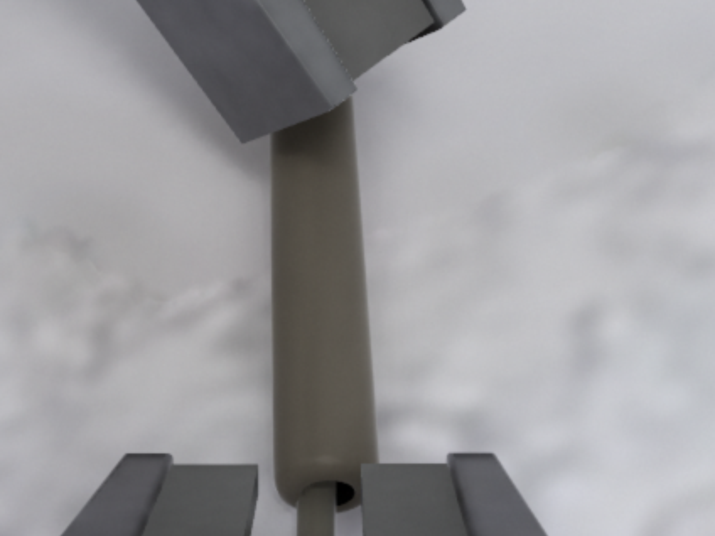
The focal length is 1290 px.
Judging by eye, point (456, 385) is 13.8 cm from the camera.
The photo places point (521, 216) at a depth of 15.3 cm.
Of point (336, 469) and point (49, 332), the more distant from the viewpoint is point (49, 332).
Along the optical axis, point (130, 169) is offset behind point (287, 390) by 3.1 cm.
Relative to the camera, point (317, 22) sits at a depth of 13.2 cm.
